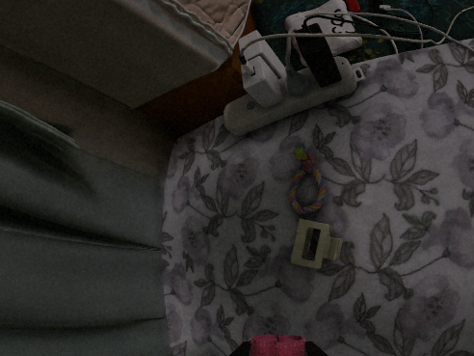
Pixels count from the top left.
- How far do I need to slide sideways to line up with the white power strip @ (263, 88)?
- left by 1.6 cm
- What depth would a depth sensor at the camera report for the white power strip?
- 28.1 cm
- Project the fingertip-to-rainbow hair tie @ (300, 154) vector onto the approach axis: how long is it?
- 18.4 cm
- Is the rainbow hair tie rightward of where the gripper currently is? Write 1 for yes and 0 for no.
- 1
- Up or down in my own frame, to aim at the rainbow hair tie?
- up
